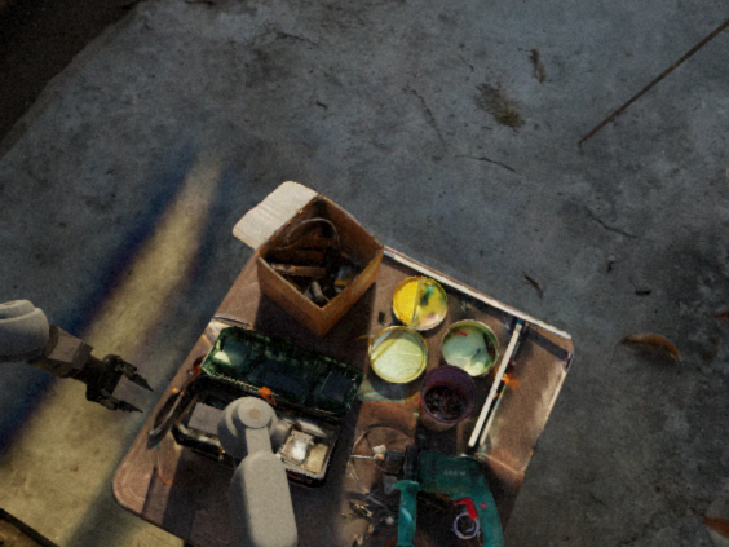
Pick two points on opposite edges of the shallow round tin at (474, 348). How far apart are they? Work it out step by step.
Actual size ≈ 13.4 cm
Edges: (444, 334), (497, 360)
Size in pixels = √((497 − 444)² + (360 − 334)²) = 59 px
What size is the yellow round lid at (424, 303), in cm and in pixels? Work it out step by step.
Actual size ≈ 12.8 cm
Edges: (391, 303), (446, 303)
Size in pixels = 446 − 391 = 55 px
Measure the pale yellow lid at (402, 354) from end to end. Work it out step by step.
Actual size ≈ 13.5 cm
Edges: (368, 354), (428, 354)
Size in pixels = 428 − 368 = 60 px
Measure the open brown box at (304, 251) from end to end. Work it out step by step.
Actual size ≈ 30.2 cm
Edges: (255, 207), (357, 299)
Size in pixels = √((357 − 255)² + (299 − 207)²) = 137 px
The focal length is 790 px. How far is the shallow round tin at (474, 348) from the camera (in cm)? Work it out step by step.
Depth = focal length × actual size / size in pixels = 790 × 13.4 / 59 = 179.4 cm
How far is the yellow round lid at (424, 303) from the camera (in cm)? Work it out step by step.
Depth = focal length × actual size / size in pixels = 790 × 12.8 / 55 = 183.9 cm
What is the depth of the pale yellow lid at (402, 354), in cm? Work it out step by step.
Depth = focal length × actual size / size in pixels = 790 × 13.5 / 60 = 177.8 cm
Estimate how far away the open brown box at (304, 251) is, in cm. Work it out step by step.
Depth = focal length × actual size / size in pixels = 790 × 30.2 / 137 = 174.1 cm
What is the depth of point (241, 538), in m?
1.15
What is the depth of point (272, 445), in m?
1.25
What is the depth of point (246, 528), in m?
1.13
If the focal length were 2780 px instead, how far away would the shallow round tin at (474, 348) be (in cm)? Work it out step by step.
Depth = focal length × actual size / size in pixels = 2780 × 13.4 / 59 = 631.4 cm
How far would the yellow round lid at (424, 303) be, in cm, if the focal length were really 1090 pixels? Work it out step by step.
Depth = focal length × actual size / size in pixels = 1090 × 12.8 / 55 = 253.7 cm
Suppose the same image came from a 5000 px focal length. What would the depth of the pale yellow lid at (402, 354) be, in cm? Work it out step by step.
Depth = focal length × actual size / size in pixels = 5000 × 13.5 / 60 = 1125.0 cm
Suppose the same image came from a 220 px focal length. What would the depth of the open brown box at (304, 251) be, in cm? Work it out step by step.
Depth = focal length × actual size / size in pixels = 220 × 30.2 / 137 = 48.5 cm
